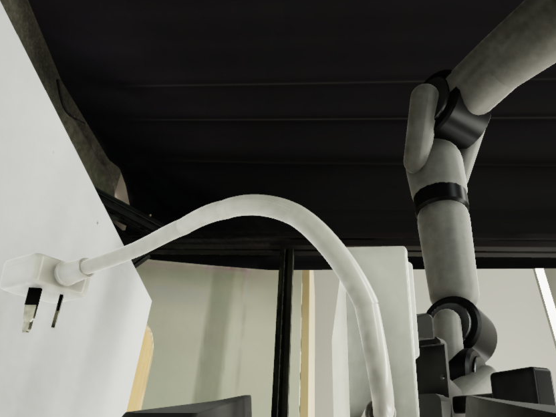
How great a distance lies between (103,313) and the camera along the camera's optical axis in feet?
1.78

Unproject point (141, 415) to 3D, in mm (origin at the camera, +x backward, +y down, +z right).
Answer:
(-132, 50, -33)

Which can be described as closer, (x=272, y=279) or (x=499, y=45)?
(x=499, y=45)

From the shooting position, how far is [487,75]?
1.980 ft

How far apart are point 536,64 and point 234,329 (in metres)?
1.38

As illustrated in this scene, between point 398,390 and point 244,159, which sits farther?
point 244,159

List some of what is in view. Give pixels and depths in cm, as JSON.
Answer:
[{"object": "white power cord", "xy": [71, 278], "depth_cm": 28.9}]

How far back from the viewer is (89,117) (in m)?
1.73

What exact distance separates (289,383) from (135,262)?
58.7 centimetres

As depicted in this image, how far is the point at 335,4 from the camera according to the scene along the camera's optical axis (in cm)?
140.1

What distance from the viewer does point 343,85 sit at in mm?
1587

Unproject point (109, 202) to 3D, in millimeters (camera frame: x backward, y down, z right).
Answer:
(-1503, -13, -446)

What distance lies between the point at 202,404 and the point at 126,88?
1594 millimetres

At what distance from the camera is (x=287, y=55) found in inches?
59.94

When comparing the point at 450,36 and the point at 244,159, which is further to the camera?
the point at 244,159

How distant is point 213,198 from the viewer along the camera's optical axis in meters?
1.88

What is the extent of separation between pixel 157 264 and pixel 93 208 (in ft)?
4.82

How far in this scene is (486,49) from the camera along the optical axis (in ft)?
1.97
